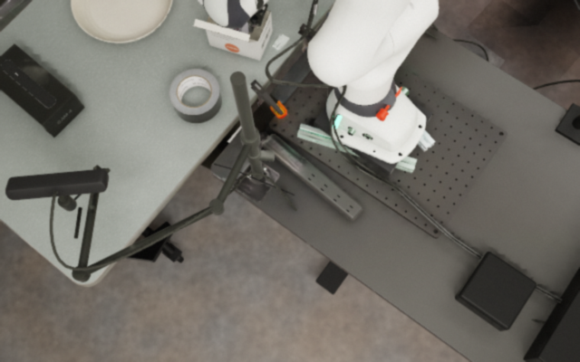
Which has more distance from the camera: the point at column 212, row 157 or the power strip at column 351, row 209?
point at column 212, row 157
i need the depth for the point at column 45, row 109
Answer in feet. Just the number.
4.7
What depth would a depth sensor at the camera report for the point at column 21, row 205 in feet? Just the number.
4.8
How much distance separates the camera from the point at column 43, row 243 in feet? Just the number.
4.7
